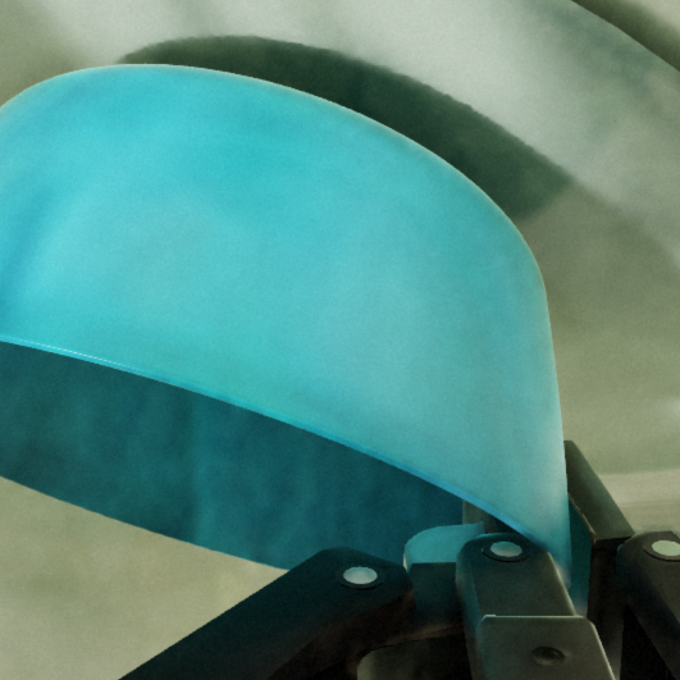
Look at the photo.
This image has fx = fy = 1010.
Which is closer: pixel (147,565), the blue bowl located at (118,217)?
The blue bowl located at (118,217).
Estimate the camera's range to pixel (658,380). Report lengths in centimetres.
Approx. 21.3 centimetres.
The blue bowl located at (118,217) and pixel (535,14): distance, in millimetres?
Approx. 55 millimetres.
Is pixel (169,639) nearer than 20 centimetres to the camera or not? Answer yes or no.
No.
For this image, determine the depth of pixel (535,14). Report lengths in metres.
Approx. 0.120 metres.
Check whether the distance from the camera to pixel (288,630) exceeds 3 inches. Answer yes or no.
Yes.
